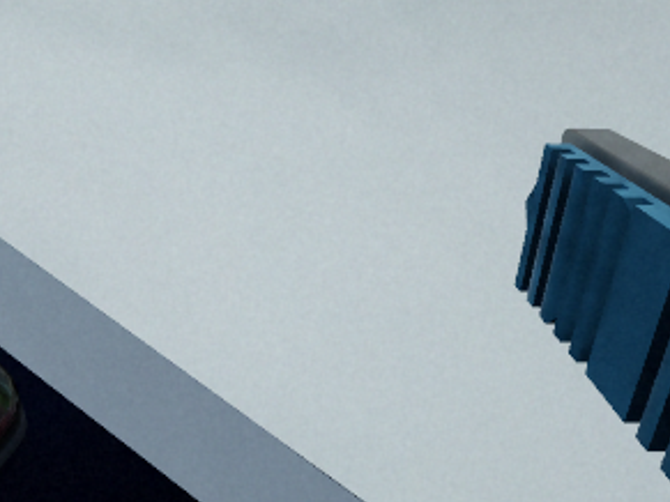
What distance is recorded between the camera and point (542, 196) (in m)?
0.09

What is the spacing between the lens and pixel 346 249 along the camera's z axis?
19.0 centimetres

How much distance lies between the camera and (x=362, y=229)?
19.4 centimetres

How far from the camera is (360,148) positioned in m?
0.21

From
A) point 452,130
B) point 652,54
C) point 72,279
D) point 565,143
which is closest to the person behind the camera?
point 565,143

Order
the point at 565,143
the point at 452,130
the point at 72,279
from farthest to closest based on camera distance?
the point at 452,130, the point at 72,279, the point at 565,143

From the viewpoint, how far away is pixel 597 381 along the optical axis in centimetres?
7.3

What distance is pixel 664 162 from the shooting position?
0.07m

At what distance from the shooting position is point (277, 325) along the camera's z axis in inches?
6.86

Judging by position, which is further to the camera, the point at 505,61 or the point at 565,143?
the point at 505,61

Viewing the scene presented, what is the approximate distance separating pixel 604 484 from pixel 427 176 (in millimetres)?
97

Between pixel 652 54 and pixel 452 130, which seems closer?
pixel 452 130

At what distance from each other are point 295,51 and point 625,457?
15.8 cm

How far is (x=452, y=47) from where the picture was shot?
0.784 ft

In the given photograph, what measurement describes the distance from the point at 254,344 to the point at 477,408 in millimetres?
59

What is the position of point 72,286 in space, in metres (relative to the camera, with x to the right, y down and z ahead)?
(-0.072, 0.010, 0.171)

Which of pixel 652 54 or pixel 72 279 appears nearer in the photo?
pixel 72 279

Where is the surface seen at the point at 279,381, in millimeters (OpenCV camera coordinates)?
(-15, 33, 167)

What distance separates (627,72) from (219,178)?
5.92 inches

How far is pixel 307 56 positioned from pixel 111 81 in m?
0.07

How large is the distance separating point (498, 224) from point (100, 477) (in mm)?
785

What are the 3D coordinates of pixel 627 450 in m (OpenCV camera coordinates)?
(0.072, 0.050, 0.172)

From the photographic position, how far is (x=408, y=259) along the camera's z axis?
191 millimetres
